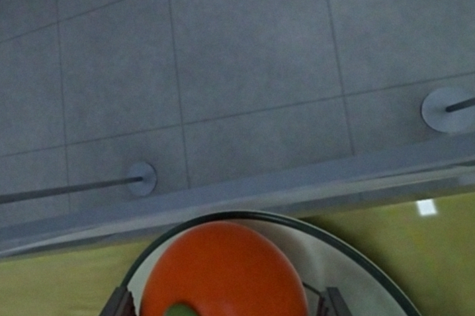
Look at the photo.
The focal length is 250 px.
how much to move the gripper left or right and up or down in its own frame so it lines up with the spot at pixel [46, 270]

Left by 13.8 centimeters; down by 4.9 centimeters

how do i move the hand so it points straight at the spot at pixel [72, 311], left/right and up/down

Left by 11.3 centimeters; down by 7.0 centimeters

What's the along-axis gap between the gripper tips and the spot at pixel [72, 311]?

Around 3.9 centimeters

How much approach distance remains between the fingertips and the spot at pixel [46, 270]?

Around 5.5 centimeters

